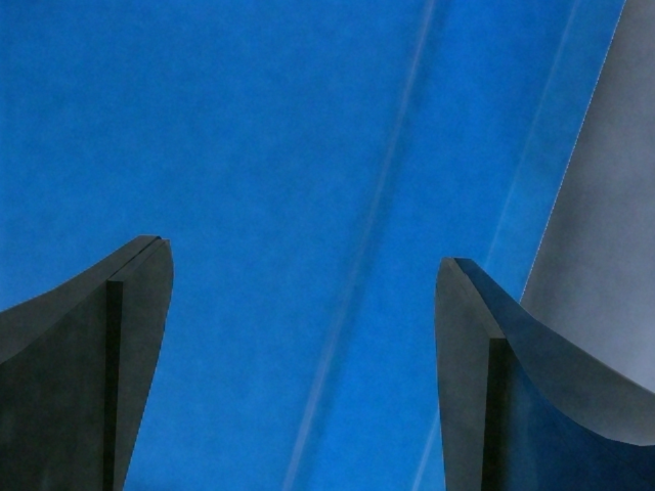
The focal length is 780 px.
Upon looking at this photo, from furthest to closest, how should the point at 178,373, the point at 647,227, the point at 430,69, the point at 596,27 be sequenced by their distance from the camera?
1. the point at 178,373
2. the point at 430,69
3. the point at 647,227
4. the point at 596,27

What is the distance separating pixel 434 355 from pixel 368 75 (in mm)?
143

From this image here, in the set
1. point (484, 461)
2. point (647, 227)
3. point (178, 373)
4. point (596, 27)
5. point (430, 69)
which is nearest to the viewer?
point (484, 461)

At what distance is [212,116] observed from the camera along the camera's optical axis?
34.8cm

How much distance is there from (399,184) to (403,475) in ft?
0.434

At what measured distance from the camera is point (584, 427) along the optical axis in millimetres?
73

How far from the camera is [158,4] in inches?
13.25

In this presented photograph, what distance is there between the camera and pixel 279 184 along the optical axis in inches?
14.03

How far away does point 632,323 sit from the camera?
0.315 m

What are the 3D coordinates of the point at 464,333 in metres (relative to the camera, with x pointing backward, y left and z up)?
(-0.123, -0.022, -0.014)

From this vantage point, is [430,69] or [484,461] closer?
[484,461]

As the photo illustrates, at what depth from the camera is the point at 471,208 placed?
10.15 inches

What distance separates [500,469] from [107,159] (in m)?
0.283

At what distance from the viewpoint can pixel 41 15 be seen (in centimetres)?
33.6

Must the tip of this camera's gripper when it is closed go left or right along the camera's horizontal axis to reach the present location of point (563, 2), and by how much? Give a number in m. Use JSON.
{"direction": "right", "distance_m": 0.072}

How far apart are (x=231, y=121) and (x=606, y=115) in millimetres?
176

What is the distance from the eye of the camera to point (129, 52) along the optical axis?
1.118ft

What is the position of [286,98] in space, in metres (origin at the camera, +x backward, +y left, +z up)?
(-0.348, 0.018, 0.065)

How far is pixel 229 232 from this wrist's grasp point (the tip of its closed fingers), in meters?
0.219

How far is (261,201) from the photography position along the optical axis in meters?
0.358

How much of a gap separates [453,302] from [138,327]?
5.4cm

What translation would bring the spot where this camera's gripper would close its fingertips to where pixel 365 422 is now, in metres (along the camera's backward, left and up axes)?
(-0.168, -0.019, -0.073)

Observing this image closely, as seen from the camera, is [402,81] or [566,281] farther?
[566,281]

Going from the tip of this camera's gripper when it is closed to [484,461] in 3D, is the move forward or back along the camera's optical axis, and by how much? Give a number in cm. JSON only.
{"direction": "back", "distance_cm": 4.0}

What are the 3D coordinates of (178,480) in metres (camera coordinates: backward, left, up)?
(-0.388, 0.074, -0.116)

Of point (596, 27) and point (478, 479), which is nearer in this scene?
point (478, 479)

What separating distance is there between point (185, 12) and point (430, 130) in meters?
0.118
